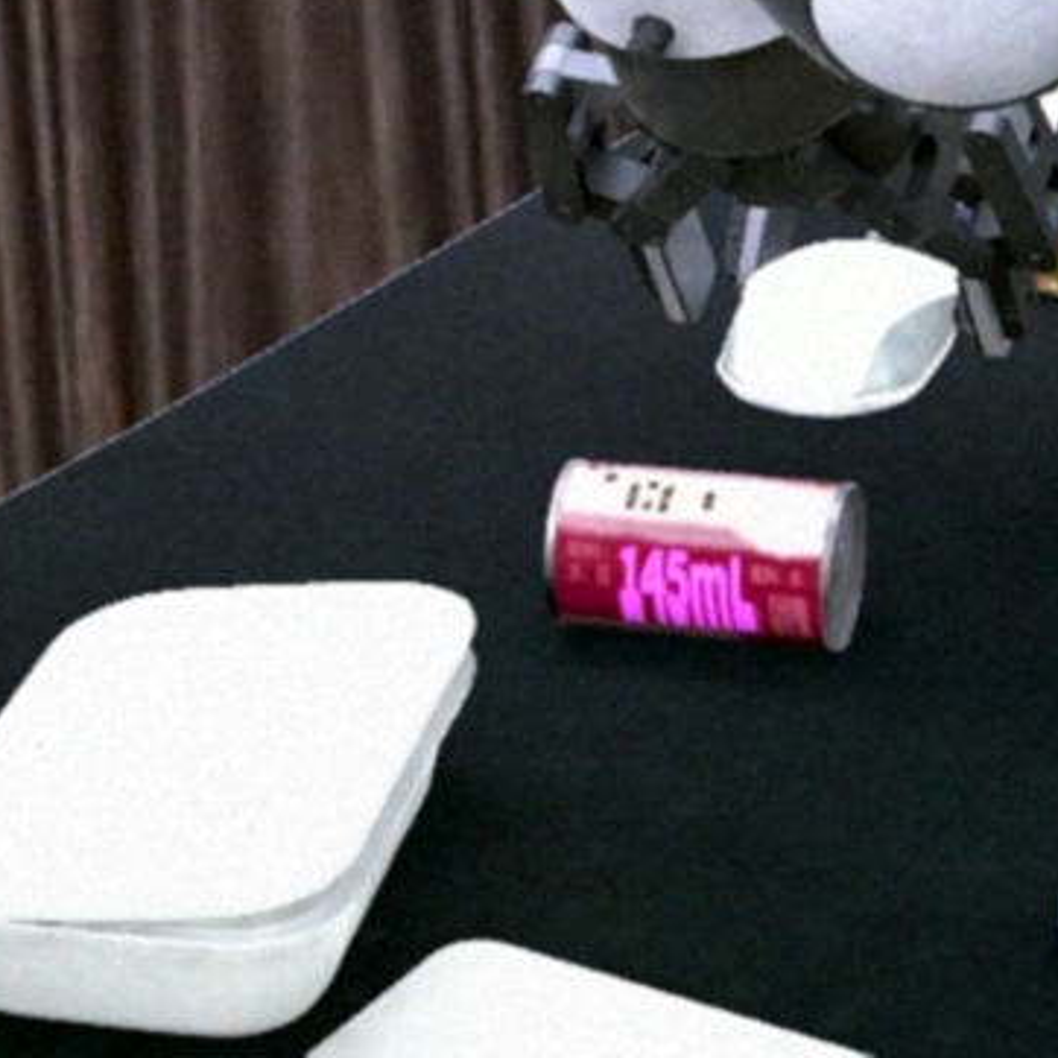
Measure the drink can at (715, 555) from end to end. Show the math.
Actual span ≈ 10.1 cm
Endpoints: (547, 541), (864, 568)
Apparent span = √((864 − 547)² + (568 − 541)²) = 318 px
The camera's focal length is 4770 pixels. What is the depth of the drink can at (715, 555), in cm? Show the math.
Distance = focal length × actual span ÷ apparent span = 4770 × 10.1 ÷ 318 = 151.5 cm
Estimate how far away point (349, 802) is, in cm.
126.0
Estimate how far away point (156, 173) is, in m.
2.224
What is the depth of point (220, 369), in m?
2.267
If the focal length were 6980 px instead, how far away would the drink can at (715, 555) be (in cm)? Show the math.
Distance = focal length × actual span ÷ apparent span = 6980 × 10.1 ÷ 318 = 221.7 cm
